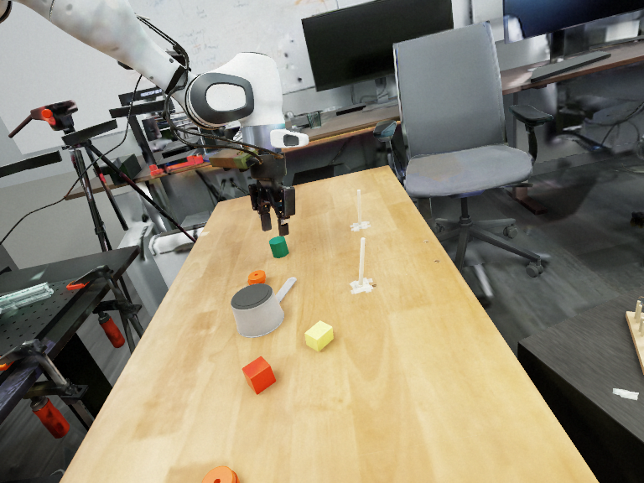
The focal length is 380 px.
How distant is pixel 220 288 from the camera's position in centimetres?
81.8

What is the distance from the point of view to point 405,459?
41.4 centimetres

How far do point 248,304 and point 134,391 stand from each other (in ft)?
0.711

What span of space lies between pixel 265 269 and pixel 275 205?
154 mm

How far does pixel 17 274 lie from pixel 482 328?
1103mm

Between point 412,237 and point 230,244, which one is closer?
point 412,237

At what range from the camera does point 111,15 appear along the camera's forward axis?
60.3 cm

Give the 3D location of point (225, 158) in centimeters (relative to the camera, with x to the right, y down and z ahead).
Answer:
(-18.1, -15.4, 72.0)

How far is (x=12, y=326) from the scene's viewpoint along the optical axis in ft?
2.382

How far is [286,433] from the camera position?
47.3cm

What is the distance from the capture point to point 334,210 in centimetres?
105.5

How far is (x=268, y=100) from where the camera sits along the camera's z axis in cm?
72.3

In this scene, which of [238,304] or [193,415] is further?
[238,304]

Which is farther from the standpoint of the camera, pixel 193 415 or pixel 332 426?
pixel 193 415

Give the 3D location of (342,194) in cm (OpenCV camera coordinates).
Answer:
(6.1, -13.9, 114.9)

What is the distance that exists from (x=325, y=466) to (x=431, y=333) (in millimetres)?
242

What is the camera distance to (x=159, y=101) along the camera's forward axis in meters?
1.009

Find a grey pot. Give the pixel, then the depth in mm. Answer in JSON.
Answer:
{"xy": [262, 319], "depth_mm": 640}

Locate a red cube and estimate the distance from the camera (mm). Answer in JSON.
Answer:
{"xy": [264, 373], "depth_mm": 534}
